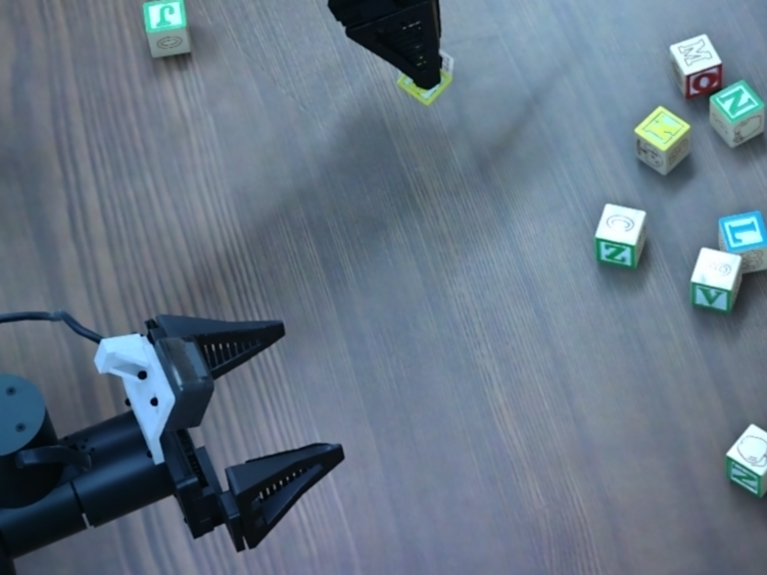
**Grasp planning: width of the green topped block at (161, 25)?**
0.03m

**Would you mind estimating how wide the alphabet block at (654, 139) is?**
0.04m

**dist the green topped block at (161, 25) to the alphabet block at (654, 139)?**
0.38m

